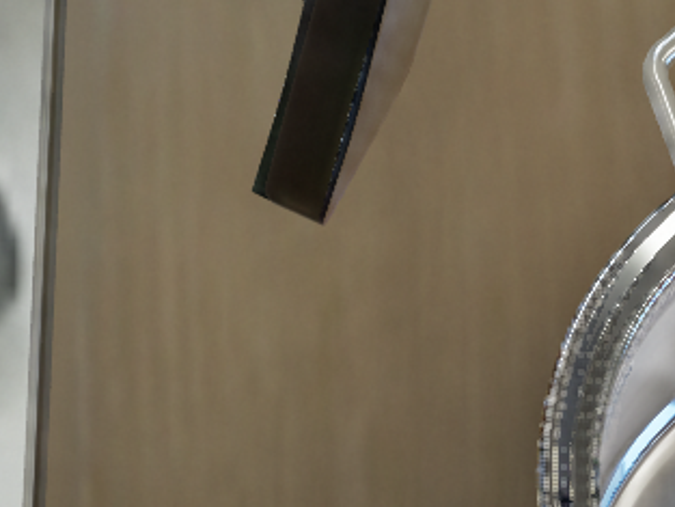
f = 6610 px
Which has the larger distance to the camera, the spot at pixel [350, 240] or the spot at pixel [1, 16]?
the spot at pixel [1, 16]
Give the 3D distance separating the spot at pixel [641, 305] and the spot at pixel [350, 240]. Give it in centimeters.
approx. 4.7 centimeters
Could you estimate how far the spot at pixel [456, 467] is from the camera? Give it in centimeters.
approx. 64.3 centimeters
